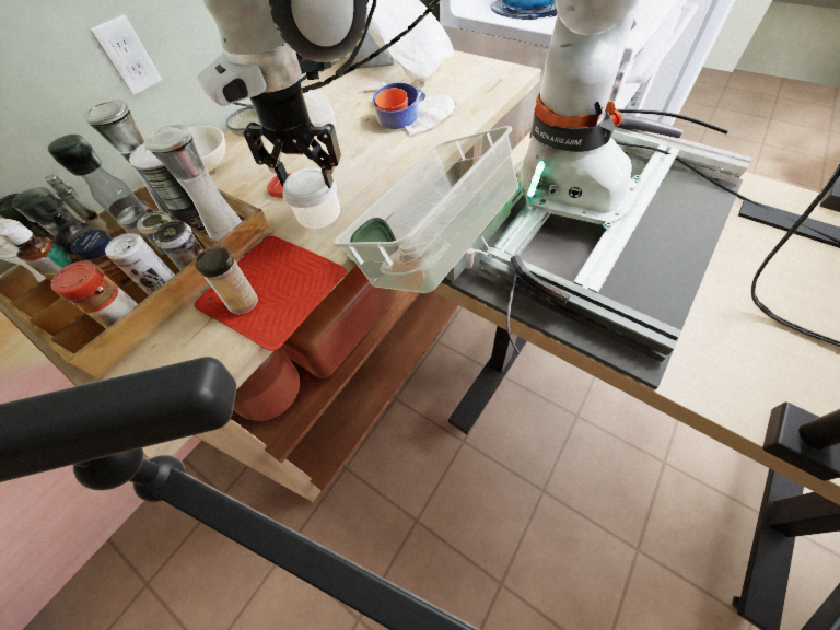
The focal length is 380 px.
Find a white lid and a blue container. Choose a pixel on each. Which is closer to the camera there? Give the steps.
White lid: at (302, 183), depth ≈ 67.3 cm
Blue container: at (394, 120), depth ≈ 87.4 cm
Comparison: 67.3 < 87.4
Closer: white lid
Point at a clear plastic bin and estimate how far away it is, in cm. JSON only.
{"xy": [432, 231], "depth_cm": 57.5}
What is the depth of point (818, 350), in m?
0.578
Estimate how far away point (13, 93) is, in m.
0.626
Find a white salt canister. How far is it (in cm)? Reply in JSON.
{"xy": [150, 267], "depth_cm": 57.6}
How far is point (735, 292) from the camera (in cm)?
64.6
